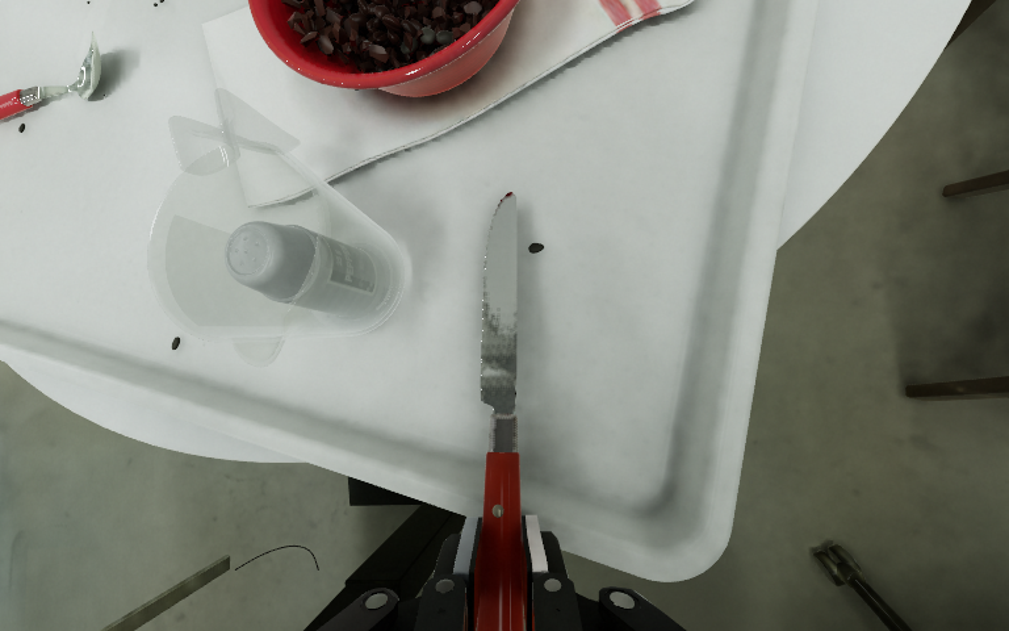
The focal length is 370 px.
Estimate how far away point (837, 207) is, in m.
0.827
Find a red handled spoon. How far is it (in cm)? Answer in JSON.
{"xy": [87, 70], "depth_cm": 28.8}
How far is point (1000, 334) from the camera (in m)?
0.746
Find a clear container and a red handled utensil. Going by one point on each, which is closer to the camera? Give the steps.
Clear container: pixel (242, 191), depth ≈ 17.0 cm
Red handled utensil: pixel (497, 519), depth ≈ 13.9 cm
Comparison: 13.9 < 17.0
Answer: red handled utensil
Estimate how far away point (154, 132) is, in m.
0.272
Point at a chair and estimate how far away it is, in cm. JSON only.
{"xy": [917, 391], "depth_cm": 73.7}
